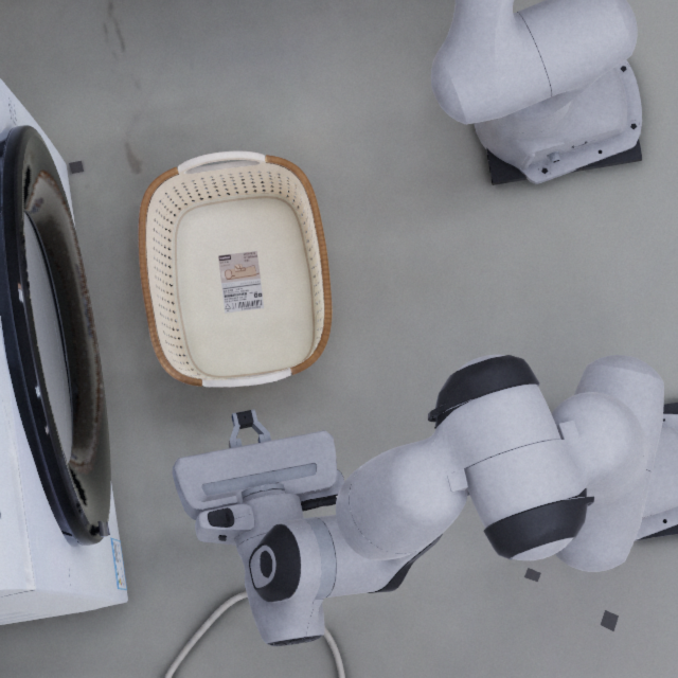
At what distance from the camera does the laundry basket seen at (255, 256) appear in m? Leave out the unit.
3.15
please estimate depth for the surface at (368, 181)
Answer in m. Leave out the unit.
3.17
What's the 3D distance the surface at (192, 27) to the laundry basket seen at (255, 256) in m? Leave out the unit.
0.33
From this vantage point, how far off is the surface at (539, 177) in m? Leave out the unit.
3.13
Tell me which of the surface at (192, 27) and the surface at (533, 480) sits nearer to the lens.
surface at (533, 480)
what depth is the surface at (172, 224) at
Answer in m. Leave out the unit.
3.16
